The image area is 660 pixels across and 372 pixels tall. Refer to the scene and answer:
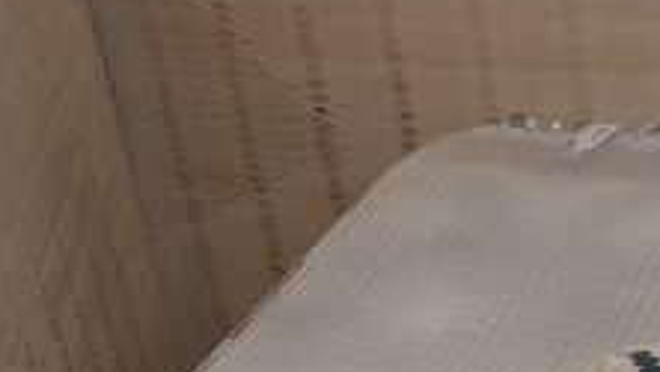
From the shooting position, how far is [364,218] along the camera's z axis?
0.864 meters

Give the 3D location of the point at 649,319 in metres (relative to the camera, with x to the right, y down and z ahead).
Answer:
(0.155, 0.065, 0.707)

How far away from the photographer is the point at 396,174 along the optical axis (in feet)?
2.996

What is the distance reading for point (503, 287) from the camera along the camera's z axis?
29.77 inches

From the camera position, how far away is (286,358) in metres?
0.733

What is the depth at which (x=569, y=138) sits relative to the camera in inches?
36.16

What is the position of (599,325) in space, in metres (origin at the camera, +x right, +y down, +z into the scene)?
(0.131, 0.068, 0.710)

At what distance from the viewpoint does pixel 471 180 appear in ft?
2.911

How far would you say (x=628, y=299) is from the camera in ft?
2.386

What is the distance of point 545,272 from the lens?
764mm

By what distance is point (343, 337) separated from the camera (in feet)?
2.434
